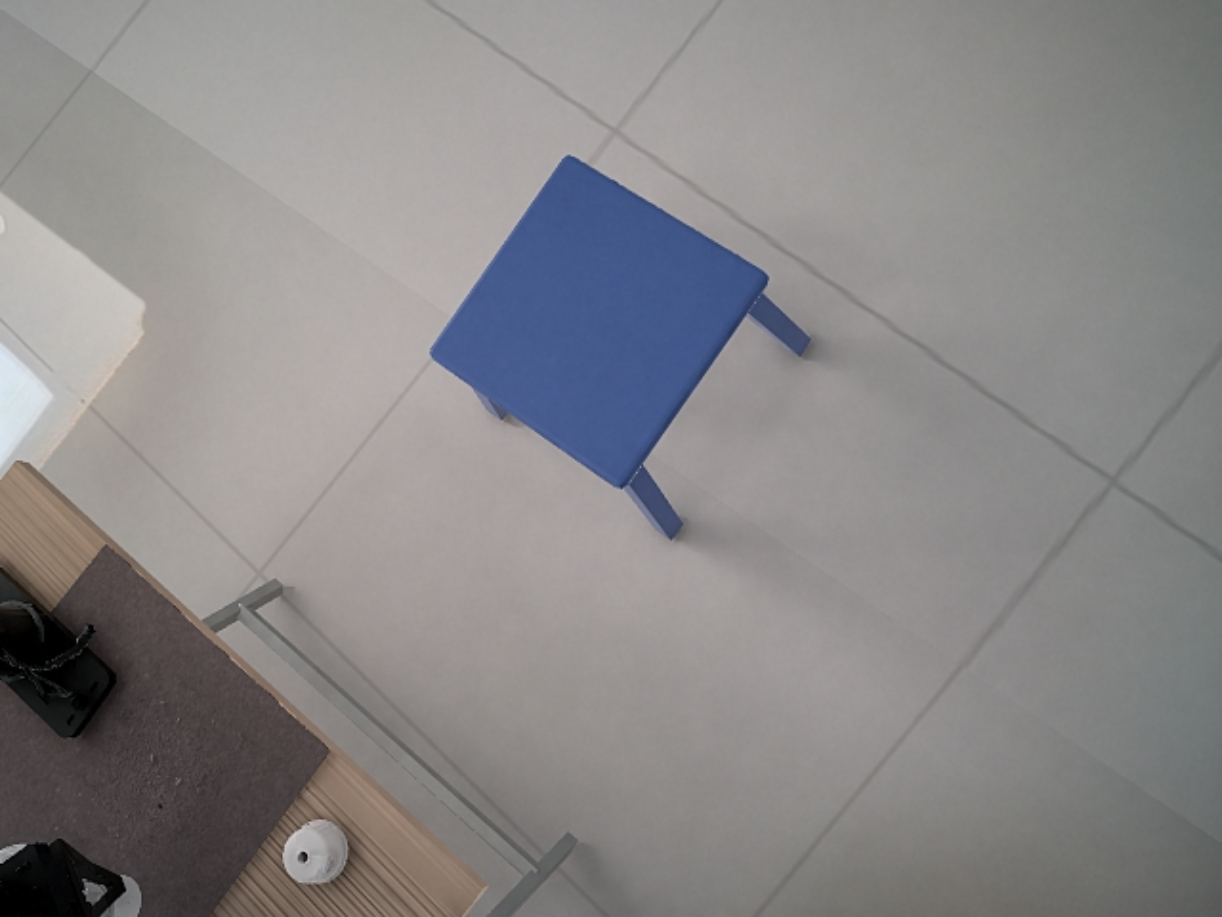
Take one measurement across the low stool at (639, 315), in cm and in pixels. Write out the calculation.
True size: about 27.8 cm
Opposite edges: (551, 443), (699, 231)
Size in the image = sqrt((699 - 551)^2 + (443 - 231)^2) = 259 px
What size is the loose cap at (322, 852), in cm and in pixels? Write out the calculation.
True size: about 5.0 cm
Opposite edges: (282, 852), (347, 852)
Size in the image = 347 - 282 = 65 px
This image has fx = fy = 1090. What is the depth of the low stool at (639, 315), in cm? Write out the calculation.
Depth = focal length * true size / size in the image = 1090 * 27.8 / 259 = 117.0 cm
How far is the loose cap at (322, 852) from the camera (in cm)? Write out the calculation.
Depth = focal length * true size / size in the image = 1090 * 5.0 / 65 = 83.8 cm
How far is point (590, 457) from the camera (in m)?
1.153
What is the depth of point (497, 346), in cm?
120.1
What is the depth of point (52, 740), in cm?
96.3
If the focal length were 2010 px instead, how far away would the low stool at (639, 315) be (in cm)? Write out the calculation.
Depth = focal length * true size / size in the image = 2010 * 27.8 / 259 = 215.7 cm
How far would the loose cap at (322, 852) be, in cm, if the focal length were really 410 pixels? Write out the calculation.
Depth = focal length * true size / size in the image = 410 * 5.0 / 65 = 31.5 cm
